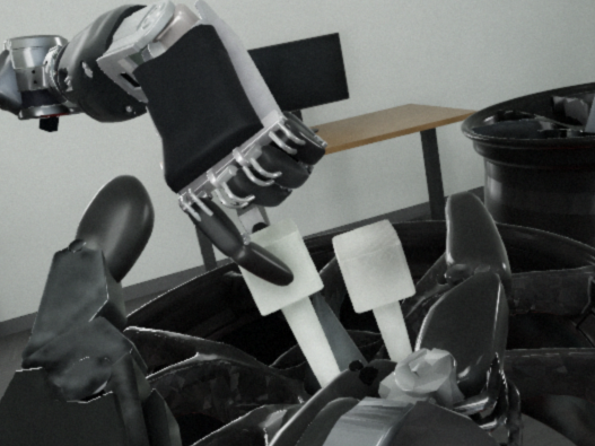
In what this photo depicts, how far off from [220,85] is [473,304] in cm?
23.4

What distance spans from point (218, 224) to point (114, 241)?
167 mm

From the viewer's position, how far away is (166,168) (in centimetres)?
33.5

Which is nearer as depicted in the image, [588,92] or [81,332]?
[81,332]

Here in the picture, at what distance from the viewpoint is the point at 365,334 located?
52.9 cm

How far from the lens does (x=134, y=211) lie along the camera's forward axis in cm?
16.9

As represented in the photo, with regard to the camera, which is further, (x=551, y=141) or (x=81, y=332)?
(x=551, y=141)

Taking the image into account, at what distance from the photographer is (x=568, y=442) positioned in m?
1.721

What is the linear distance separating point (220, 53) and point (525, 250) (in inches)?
12.98

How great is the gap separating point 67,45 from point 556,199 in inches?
26.86

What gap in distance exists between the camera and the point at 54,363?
145 mm

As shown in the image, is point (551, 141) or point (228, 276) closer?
point (228, 276)

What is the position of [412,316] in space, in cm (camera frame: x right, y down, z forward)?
(8.9, 7.3, 47.1)

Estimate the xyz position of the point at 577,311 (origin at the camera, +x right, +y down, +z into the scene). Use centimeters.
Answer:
(21.5, 6.8, 46.3)

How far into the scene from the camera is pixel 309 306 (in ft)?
1.276

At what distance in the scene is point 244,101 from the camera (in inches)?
12.98

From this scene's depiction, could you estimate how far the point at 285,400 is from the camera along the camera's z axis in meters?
0.460
